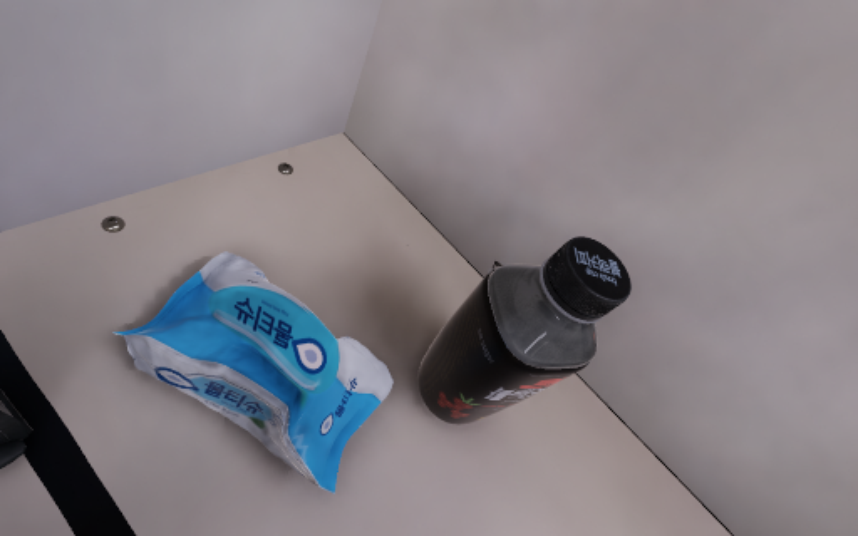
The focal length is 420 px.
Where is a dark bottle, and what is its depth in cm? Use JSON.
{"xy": [478, 369], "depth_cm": 23.6}
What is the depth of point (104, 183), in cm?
28.7
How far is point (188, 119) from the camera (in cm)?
29.7
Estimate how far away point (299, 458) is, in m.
0.22
